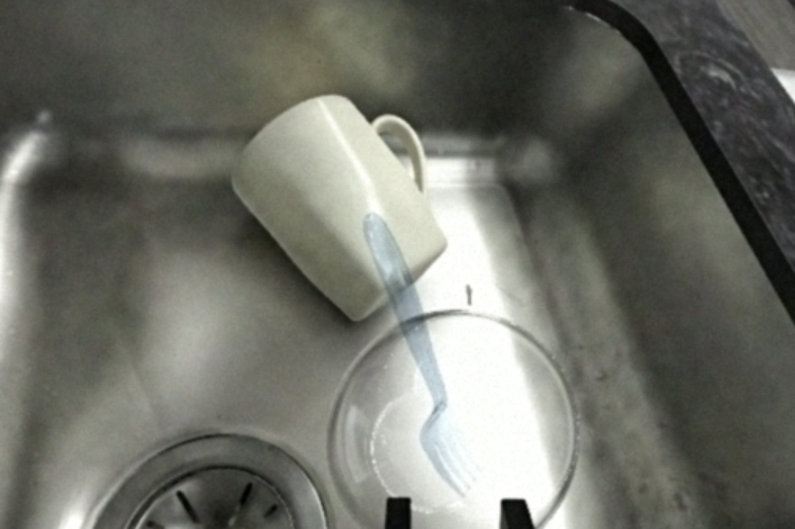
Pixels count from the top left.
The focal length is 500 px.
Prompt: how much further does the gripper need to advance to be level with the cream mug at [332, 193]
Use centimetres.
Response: 14.5 centimetres along the approach axis.

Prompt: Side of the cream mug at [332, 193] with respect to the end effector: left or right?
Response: Left!

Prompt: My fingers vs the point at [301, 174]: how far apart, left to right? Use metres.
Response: I'd say 0.073 metres left.

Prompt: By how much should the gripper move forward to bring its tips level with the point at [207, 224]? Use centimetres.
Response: It's 19.9 centimetres.

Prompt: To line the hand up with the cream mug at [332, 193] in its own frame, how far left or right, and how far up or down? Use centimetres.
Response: Move 5.7 centimetres left and 8.9 centimetres up.

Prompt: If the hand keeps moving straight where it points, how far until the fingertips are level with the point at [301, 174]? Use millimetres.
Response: Approximately 146 millimetres.

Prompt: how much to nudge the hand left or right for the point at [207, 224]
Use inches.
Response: Approximately 5.8 inches left.

